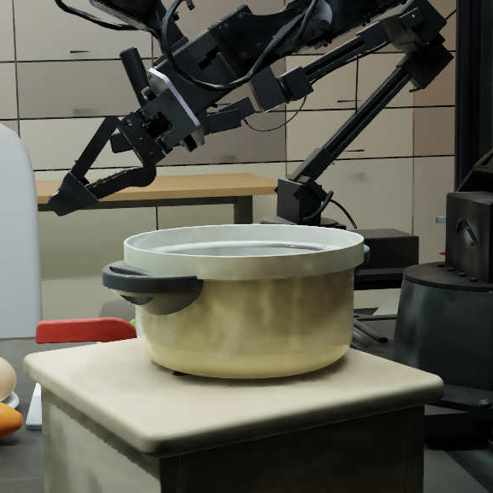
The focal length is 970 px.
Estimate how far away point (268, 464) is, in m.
0.401
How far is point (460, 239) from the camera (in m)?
0.743
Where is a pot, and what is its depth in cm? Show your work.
Position in the image: (308, 323)
Edge pixels: (129, 301), (353, 301)
Size in the image = 353 − 129 = 224 px
Actual size ≈ 10.3 cm
Depth = focal length × actual size ÷ size in the image = 970 × 10.3 ÷ 224 = 44.6 cm
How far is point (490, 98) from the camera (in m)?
1.048
